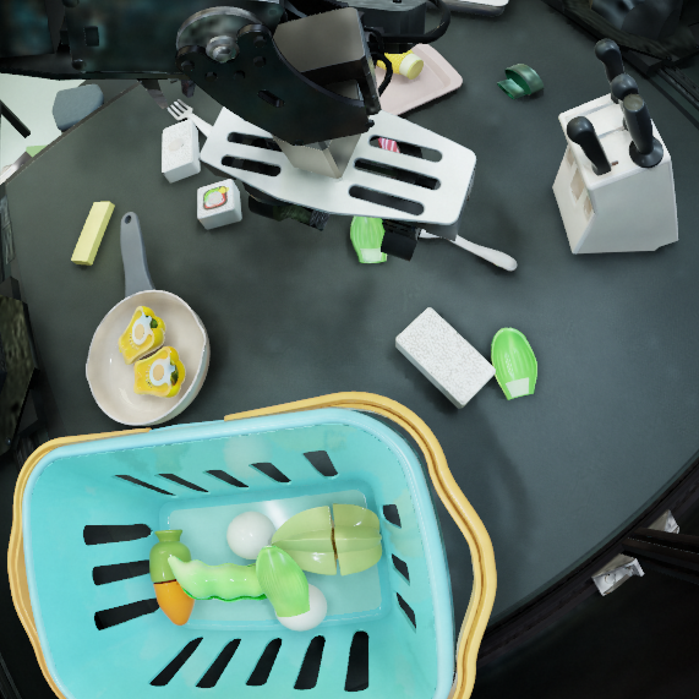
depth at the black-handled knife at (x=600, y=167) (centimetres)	24.0
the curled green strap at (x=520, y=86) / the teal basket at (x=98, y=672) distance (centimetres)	64.8
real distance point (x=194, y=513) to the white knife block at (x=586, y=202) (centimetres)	39.7
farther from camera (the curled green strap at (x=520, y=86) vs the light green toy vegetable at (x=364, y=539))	curled green strap
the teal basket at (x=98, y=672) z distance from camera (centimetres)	20.6
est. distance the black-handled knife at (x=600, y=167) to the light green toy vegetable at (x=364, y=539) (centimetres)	28.5
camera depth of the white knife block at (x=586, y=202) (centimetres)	30.2
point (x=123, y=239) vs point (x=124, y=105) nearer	point (x=123, y=239)
